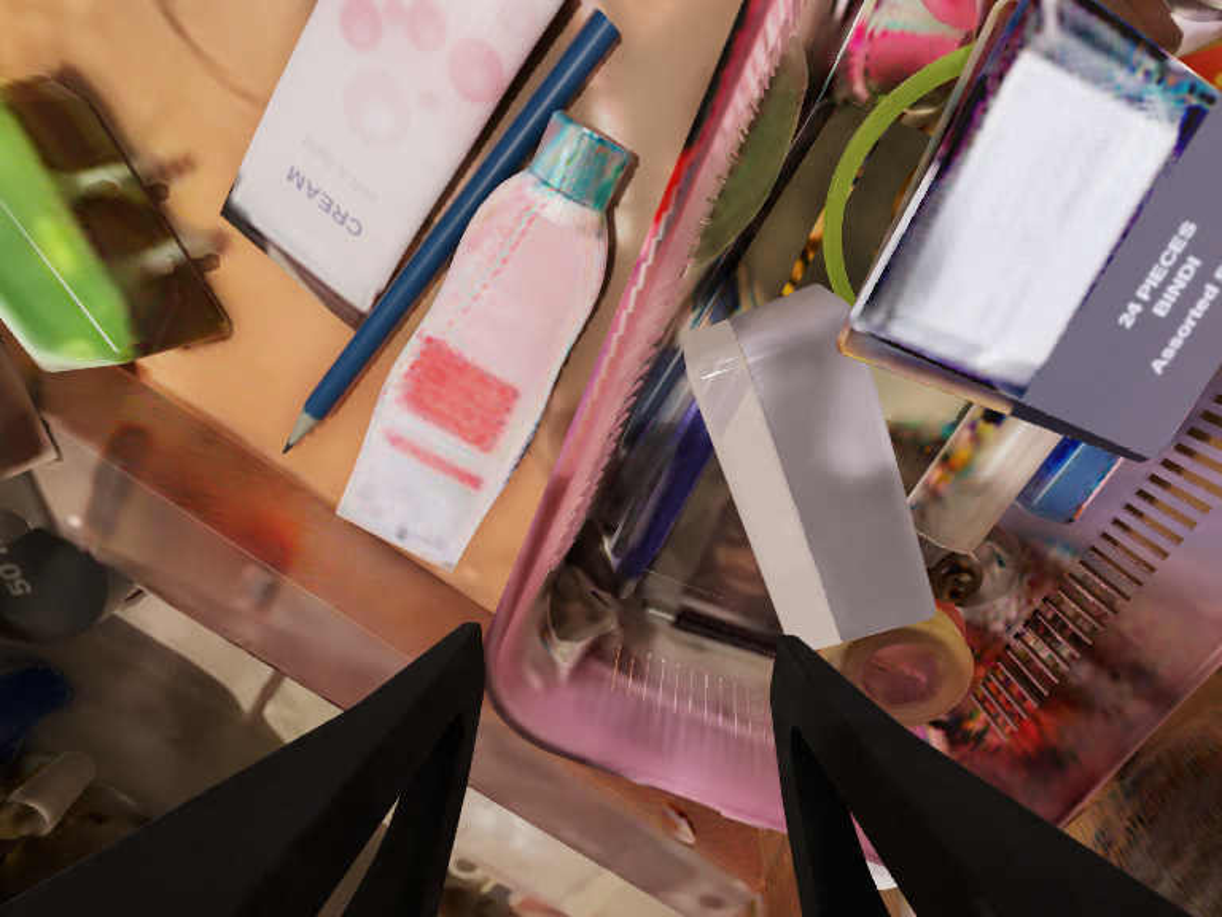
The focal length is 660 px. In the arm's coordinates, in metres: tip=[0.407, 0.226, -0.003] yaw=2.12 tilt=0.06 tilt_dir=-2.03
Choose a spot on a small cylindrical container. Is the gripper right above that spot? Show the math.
Small cylindrical container: pixel (34, 803)
Going straight down, the gripper lands at: (641, 473)
Error right in the image ≈ -0.229 m
Error up in the image ≈ -0.152 m
Image right, in the arm's axes = (cos(yaw), sin(yaw)) = (cos(2.12), sin(2.12)) = (-0.522, 0.853)
Image up, in the arm's axes = (-sin(yaw), cos(yaw)) = (-0.853, -0.522)
Move = error right × image right + error up × image up = -0.229 × (-0.522, 0.853) + (-0.152) × (-0.853, -0.522) = (0.249, -0.116) m
Goal = tip + move = (0.407, 0.226) + (0.249, -0.116) = (0.656, 0.110) m
Distance to move = √(0.249² + (-0.116)²) = 0.275 m
Lined up (within 0.02 m)? 0.275 ≥ 0.02, so no
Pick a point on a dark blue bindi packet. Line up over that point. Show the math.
Dark blue bindi packet: pixel (1065, 120)
Going straight down, the gripper lands at: (641, 473)
Error right in the image ≈ 0.075 m
Error up in the image ≈ 0.089 m
Image right, in the arm's axes = (cos(yaw), sin(yaw)) = (cos(2.12), sin(2.12)) = (-0.522, 0.853)
Image up, in the arm's axes = (-sin(yaw), cos(yaw)) = (-0.853, -0.522)
Move = error right × image right + error up × image up = 0.075 × (-0.522, 0.853) + 0.089 × (-0.853, -0.522) = (-0.115, 0.018) m
Goal = tip + move = (0.407, 0.226) + (-0.115, 0.018) = (0.292, 0.244) m
Distance to move = √((-0.115)² + 0.018²) = 0.116 m
Lined up before the move (within 0.02 m)? 0.116 ≥ 0.02, so no
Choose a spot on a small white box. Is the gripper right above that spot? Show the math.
Small white box: pixel (845, 470)
Going straight down, the gripper lands at: (641, 473)
Error right in the image ≈ 0.046 m
Error up in the image ≈ 0.018 m
Image right, in the arm's axes = (cos(yaw), sin(yaw)) = (cos(2.12), sin(2.12)) = (-0.522, 0.853)
Image up, in the arm's axes = (-sin(yaw), cos(yaw)) = (-0.853, -0.522)
Move = error right × image right + error up × image up = 0.046 × (-0.522, 0.853) + 0.018 × (-0.853, -0.522) = (-0.039, 0.030) m
Goal = tip + move = (0.407, 0.226) + (-0.039, 0.030) = (0.368, 0.256) m
Distance to move = √((-0.039)² + 0.030²) = 0.049 m
Lined up (within 0.02 m)? 0.049 ≥ 0.02, so no
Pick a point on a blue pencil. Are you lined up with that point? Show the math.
Blue pencil: pixel (556, 99)
Going straight down, the gripper lands at: (641, 473)
Error right in the image ≈ -0.025 m
Error up in the image ≈ 0.094 m
Image right, in the arm's axes = (cos(yaw), sin(yaw)) = (cos(2.12), sin(2.12)) = (-0.522, 0.853)
Image up, in the arm's axes = (-sin(yaw), cos(yaw)) = (-0.853, -0.522)
Move = error right × image right + error up × image up = -0.025 × (-0.522, 0.853) + 0.094 × (-0.853, -0.522) = (-0.067, -0.070) m
Goal = tip + move = (0.407, 0.226) + (-0.067, -0.070) = (0.340, 0.156) m
Distance to move = √((-0.067)² + (-0.070)²) = 0.097 m
Lined up (within 0.02 m)? 0.097 ≥ 0.02, so no
